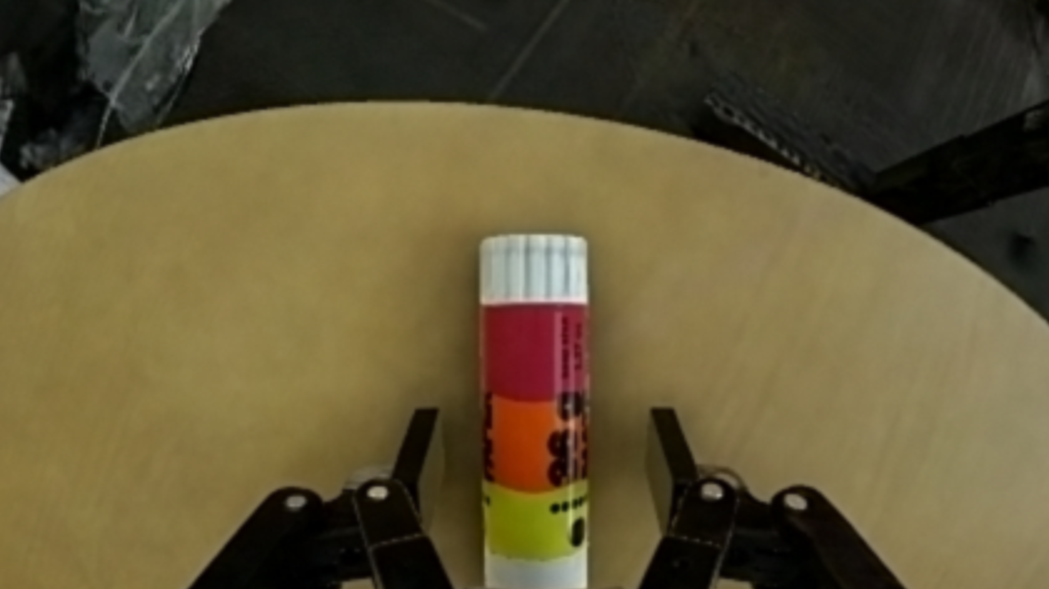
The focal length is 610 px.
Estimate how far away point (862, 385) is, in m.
0.182
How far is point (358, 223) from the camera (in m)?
0.183
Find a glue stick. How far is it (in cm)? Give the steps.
Pixel: (518, 445)
Edge pixels: (482, 398), (586, 398)
Apparent size = 586 - 482 = 104 px
Real size: about 2.7 cm
Distance = focal length * real size / apparent size = 610 * 2.7 / 104 = 15.8 cm
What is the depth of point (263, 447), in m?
0.178
